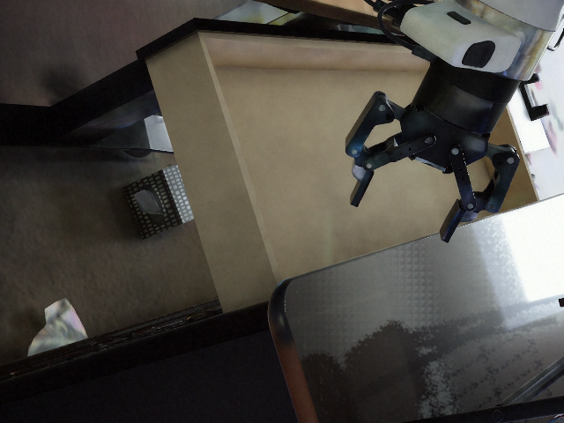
Looking through the camera, pixel (x=532, y=100) is about 93 inches away.
The estimated depth of pixel (x=103, y=377) from the camera is 39 inches.
Pixel (x=468, y=264) and pixel (x=532, y=100) are 53 inches apart.
The range from the camera to pixel (x=138, y=364) is 37 inches.
The distance between the camera and pixel (x=468, y=264) comes out to 44 inches.
Pixel (x=103, y=377) and pixel (x=367, y=234) are 16 inches apart.
